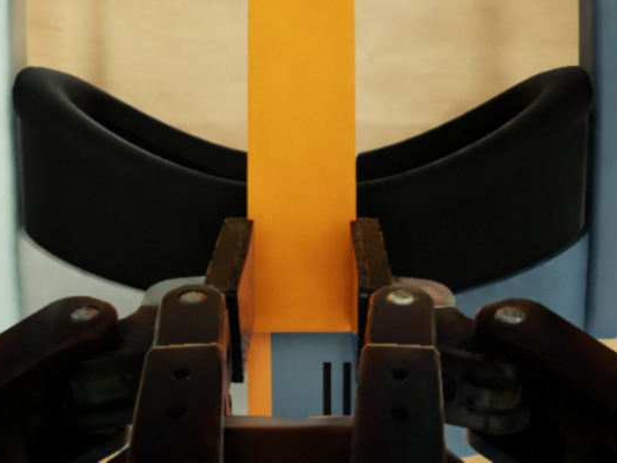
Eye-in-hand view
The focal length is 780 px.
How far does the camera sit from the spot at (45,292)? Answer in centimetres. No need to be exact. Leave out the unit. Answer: 20
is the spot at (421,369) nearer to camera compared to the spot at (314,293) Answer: Yes
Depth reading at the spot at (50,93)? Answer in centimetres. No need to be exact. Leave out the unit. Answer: 20
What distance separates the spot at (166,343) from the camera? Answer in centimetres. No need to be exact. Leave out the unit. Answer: 12
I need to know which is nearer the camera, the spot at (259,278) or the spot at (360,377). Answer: spot at (360,377)
